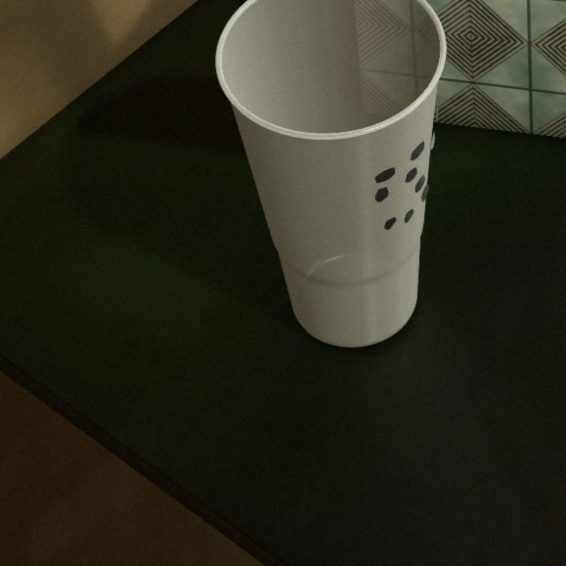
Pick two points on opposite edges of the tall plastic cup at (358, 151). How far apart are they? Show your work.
Actual size ≈ 8.3 cm
Edges: (256, 185), (432, 127)
Apparent size = sqrt((432 - 256)^2 + (185 - 127)^2) = 185 px
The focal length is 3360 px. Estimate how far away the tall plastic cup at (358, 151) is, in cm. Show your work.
Distance from the camera = focal length * actual size / apparent size = 3360 * 8.3 / 185 = 150.7 cm
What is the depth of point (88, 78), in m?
1.66
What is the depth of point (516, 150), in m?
1.63
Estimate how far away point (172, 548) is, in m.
1.96
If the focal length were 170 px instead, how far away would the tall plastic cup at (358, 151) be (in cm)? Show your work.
Distance from the camera = focal length * actual size / apparent size = 170 * 8.3 / 185 = 7.6 cm
